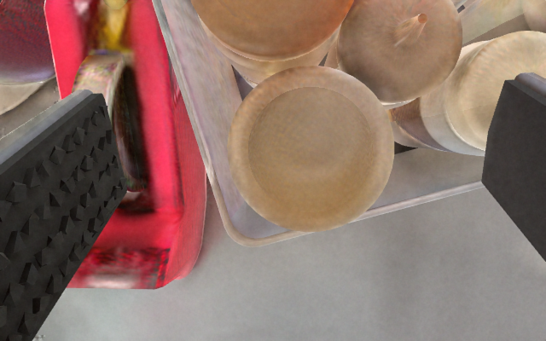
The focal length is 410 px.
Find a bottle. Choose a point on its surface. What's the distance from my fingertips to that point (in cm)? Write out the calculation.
Where the fingertips would meet: pixel (300, 138), depth ≈ 9.2 cm
Bottle: pixel (313, 179), depth ≈ 15.3 cm
Forward = object depth - fingertip depth = 15.3 - 9.2 = 6.1 cm
Right of the fingertips ≈ 0.9 cm
Down from the fingertips ≈ 1.0 cm
Total distance = √(forward² + right² + down²) = √(6.1² + 0.9² + 1.0²) = 6.2 cm
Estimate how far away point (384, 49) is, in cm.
16.0
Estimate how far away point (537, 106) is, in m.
0.072
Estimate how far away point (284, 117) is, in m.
0.151
